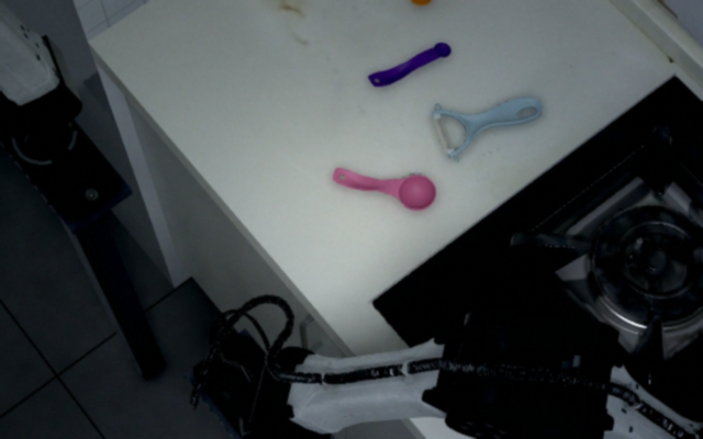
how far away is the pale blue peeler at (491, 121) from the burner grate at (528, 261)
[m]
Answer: 0.19
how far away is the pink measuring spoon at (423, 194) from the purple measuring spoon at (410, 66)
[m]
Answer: 0.16
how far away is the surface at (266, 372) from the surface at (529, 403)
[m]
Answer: 0.32
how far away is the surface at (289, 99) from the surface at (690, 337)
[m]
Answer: 0.52
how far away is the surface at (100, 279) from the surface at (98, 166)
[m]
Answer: 0.36
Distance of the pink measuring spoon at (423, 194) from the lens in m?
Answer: 1.49
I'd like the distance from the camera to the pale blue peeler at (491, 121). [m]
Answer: 1.53
